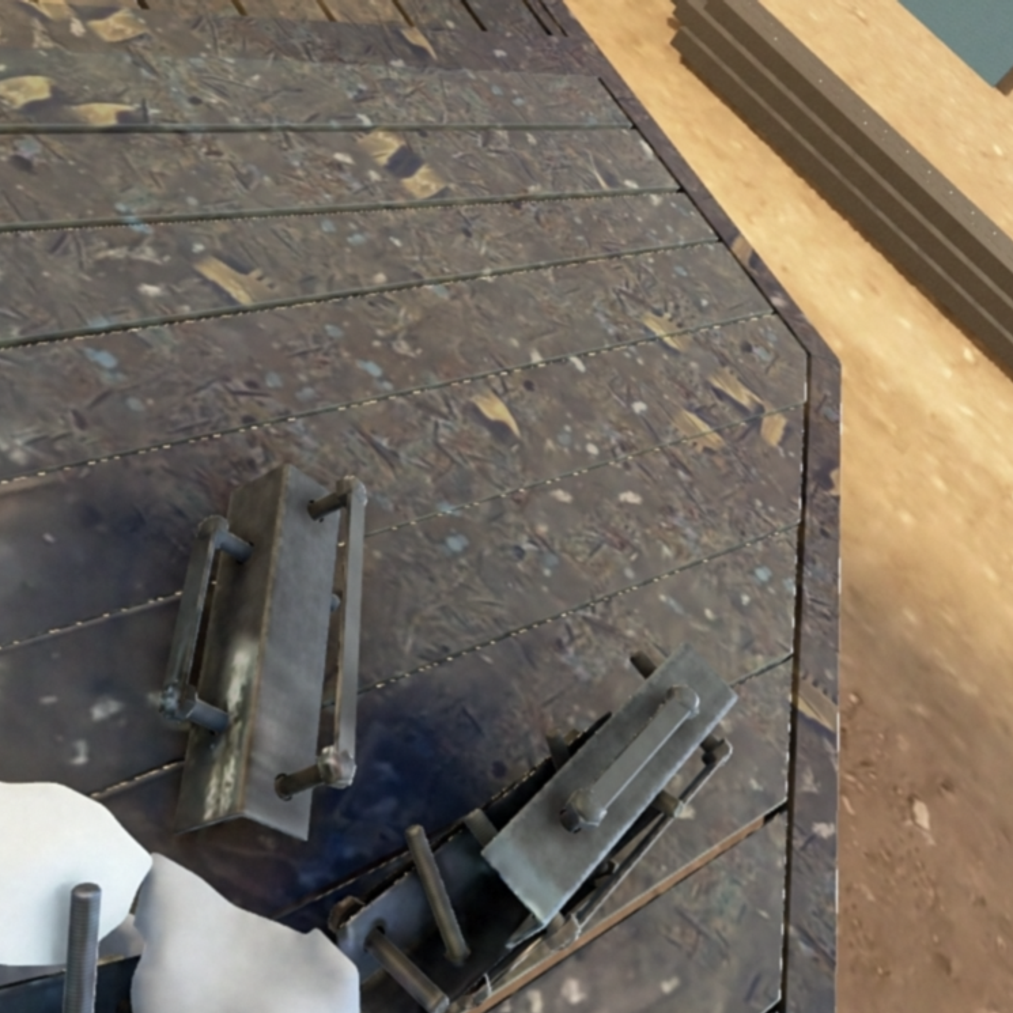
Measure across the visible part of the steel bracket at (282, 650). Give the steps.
Real span ≈ 6.7 cm
Edge pixels: (171, 646), (358, 654)
Span in pixels = √((358 - 171)² + (654 - 646)²) = 187 px
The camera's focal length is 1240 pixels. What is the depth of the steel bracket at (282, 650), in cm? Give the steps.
Depth = focal length · real span / span in pixels = 1240 · 6.7 / 187 = 44.4 cm
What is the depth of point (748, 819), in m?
0.568
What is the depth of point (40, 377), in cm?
51.9
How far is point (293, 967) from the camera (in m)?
0.373
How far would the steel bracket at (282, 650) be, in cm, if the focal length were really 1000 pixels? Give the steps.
Depth = focal length · real span / span in pixels = 1000 · 6.7 / 187 = 35.8 cm
